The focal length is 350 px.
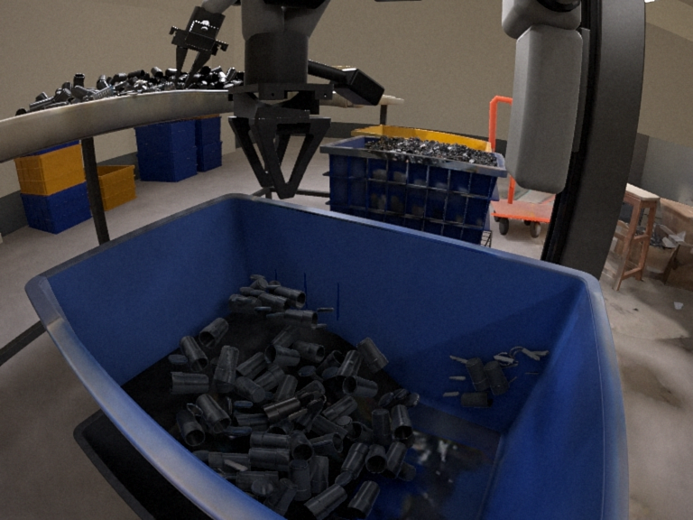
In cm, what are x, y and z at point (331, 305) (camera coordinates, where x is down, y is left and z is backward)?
(7.2, 2.3, -55.2)

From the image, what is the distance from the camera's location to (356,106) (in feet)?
3.282

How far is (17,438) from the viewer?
0.585m

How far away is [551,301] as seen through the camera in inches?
14.66

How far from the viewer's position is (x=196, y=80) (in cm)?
64.4

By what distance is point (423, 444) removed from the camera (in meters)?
0.447

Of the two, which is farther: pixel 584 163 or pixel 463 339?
pixel 584 163

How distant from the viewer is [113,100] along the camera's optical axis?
11.35 inches

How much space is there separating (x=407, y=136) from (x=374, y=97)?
1457mm

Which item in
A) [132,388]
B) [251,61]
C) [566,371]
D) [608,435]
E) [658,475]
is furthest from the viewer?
[658,475]

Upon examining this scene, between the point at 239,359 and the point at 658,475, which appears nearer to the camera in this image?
the point at 239,359

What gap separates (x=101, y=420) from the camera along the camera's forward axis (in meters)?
0.437

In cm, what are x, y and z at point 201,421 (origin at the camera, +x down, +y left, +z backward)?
(19.5, 17.5, -37.3)

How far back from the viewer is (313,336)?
1.848ft

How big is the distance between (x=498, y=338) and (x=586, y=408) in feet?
0.700

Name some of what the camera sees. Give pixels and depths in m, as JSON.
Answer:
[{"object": "wooden stool", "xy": [639, 197], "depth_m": 1.271}]

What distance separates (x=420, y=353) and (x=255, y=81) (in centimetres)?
41.2

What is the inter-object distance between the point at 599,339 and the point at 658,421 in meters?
0.991
